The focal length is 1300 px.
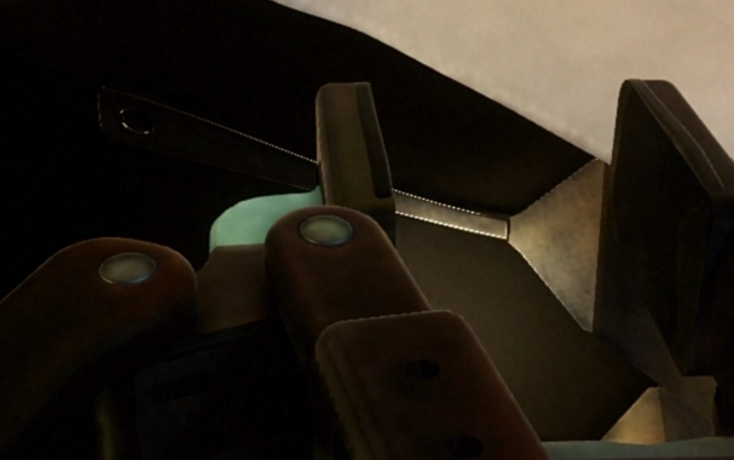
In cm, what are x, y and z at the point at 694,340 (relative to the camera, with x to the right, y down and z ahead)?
(3.5, 1.2, 14.0)

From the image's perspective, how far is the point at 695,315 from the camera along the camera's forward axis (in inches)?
5.45

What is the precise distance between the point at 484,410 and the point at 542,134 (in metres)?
0.264

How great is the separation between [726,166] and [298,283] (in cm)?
5.4

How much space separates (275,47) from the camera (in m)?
0.387

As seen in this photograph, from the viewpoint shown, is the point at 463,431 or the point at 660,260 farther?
the point at 660,260

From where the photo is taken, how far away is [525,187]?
14.08 inches

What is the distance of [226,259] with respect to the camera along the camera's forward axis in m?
0.127

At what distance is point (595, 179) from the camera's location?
341 mm

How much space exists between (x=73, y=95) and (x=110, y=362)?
35.4 cm

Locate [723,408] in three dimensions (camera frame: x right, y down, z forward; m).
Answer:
(0.037, 0.018, 0.135)

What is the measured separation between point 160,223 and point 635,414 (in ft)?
0.579

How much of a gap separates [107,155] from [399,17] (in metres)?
0.165

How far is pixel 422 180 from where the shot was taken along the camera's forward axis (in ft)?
1.235

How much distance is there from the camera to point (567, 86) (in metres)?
0.304

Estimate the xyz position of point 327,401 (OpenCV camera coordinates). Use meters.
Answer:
(-0.003, 0.013, 0.099)

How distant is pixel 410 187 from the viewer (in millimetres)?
380

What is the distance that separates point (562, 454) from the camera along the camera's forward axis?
9.9 cm
